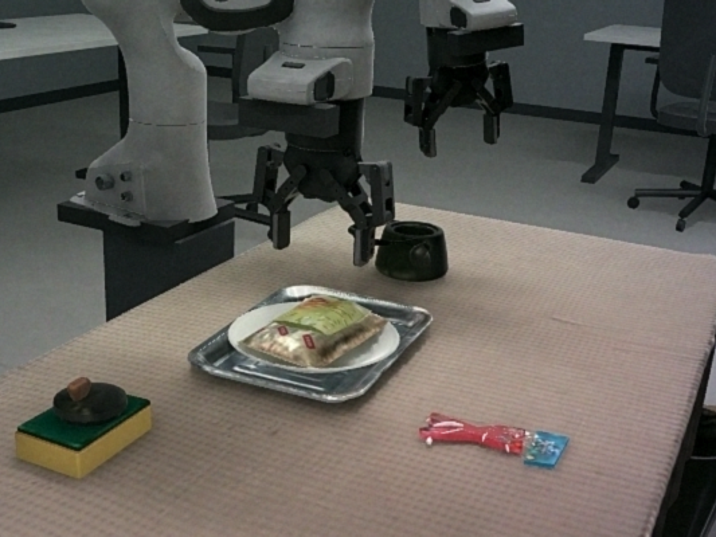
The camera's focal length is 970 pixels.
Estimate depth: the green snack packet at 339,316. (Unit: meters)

1.00 m

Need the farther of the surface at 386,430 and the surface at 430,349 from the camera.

The surface at 430,349

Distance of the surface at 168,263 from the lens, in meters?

1.40 m

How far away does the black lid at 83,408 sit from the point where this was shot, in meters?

0.81 m

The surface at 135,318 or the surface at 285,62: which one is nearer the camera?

The surface at 285,62

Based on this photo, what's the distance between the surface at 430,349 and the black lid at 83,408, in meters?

0.40 m

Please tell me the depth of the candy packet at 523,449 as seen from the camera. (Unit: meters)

0.86 m

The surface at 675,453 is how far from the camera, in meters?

0.88 m

